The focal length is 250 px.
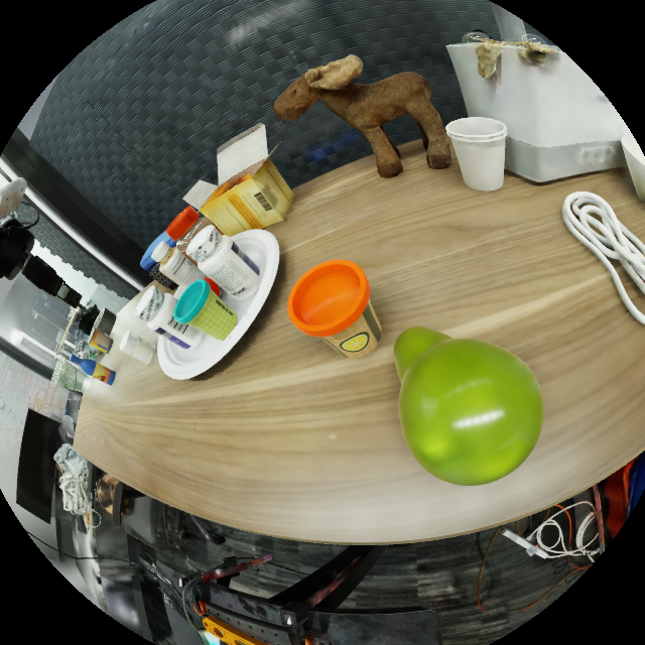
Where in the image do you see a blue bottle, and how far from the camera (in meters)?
(94,367), 0.348 meters

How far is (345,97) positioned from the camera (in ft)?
0.649

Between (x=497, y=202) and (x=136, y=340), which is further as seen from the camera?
(x=136, y=340)

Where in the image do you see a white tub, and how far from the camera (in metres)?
(481, 139), 0.144 metres

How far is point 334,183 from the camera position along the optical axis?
1.064ft

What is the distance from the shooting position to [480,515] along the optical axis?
8.8 centimetres

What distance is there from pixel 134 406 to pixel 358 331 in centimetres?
36.8

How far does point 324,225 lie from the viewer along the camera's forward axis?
0.278m

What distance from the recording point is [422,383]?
0.093 m

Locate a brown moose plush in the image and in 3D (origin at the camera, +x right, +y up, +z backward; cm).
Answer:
[376, 100], at (5.9, 24.3, -19.3)

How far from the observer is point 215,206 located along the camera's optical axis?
1.015 feet

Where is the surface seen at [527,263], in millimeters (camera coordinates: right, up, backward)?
(157, 45, -143)

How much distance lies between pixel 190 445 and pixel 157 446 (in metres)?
0.074

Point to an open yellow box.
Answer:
(260, 209)

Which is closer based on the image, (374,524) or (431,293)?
(374,524)

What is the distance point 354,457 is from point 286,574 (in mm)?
1495

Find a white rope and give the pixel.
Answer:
(570, 200)

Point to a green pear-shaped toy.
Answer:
(481,393)

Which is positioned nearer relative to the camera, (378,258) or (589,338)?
(589,338)

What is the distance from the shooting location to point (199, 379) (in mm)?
247

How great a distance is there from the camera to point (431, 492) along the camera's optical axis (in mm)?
109

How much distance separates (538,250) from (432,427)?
17.5 cm

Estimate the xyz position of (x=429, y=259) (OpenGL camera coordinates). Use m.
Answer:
(0.088, 0.052, -0.187)
